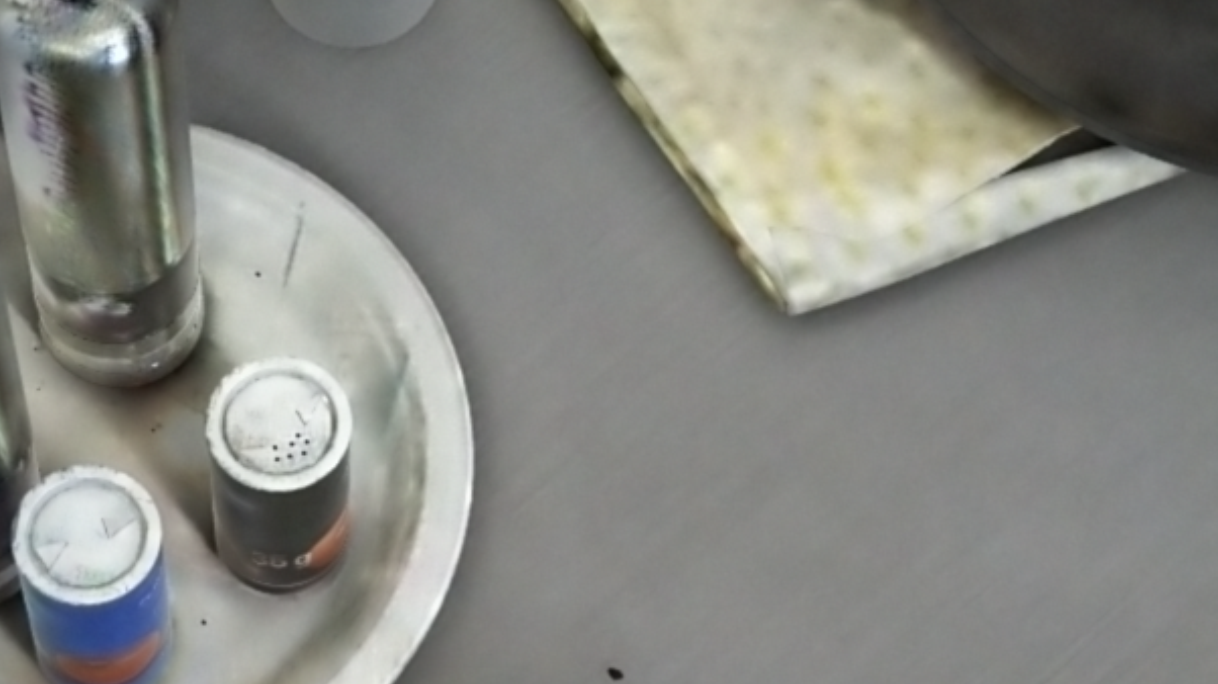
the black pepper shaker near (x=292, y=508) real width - 3.9 cm
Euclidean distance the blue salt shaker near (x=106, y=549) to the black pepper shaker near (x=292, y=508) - 5.5 cm
